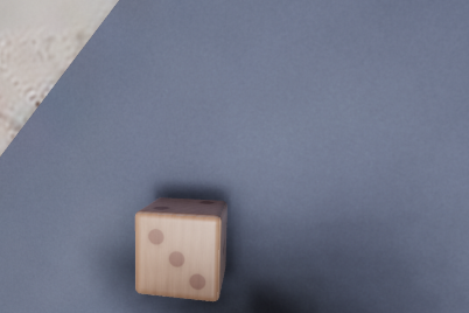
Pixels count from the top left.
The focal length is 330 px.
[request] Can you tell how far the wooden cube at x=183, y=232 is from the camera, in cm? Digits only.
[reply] 10.8
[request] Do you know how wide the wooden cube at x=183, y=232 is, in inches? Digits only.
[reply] 1.3
